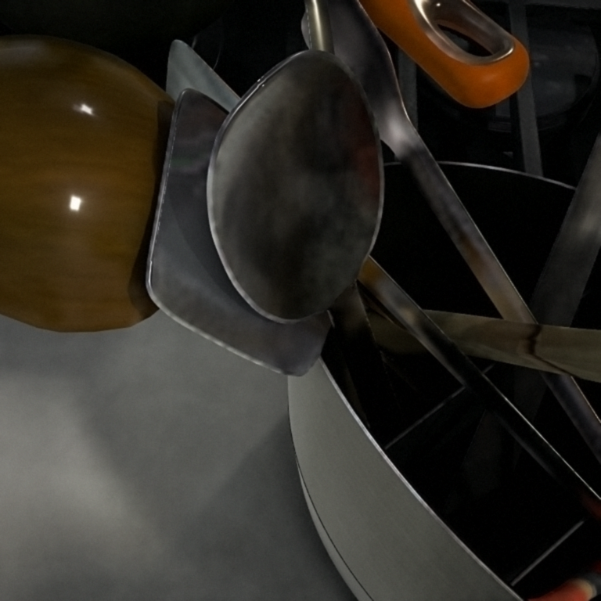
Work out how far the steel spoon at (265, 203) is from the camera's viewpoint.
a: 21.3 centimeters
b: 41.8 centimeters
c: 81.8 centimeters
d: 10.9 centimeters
a
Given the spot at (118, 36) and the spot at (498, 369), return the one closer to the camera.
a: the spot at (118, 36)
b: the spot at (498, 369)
b
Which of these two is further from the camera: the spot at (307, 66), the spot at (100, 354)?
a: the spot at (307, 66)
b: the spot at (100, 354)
b
